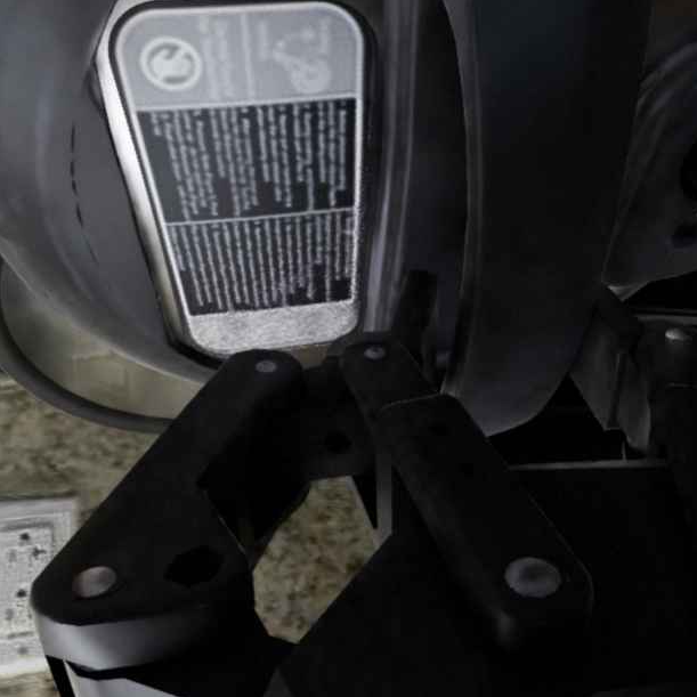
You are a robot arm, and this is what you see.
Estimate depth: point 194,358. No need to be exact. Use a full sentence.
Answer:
From the viewpoint of this photo, point 194,358 is 8 in away.
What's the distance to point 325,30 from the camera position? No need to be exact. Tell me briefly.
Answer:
Point 325,30 sits 5 in from the camera.
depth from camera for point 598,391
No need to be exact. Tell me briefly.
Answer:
In camera coordinates, point 598,391 has a depth of 6 in.
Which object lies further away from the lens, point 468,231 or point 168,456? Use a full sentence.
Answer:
In terms of distance to the camera, between point 468,231 and point 168,456 the larger belongs to point 468,231.
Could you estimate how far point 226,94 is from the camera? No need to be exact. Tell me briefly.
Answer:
Along the camera's viewing axis, point 226,94 is 6 in out.
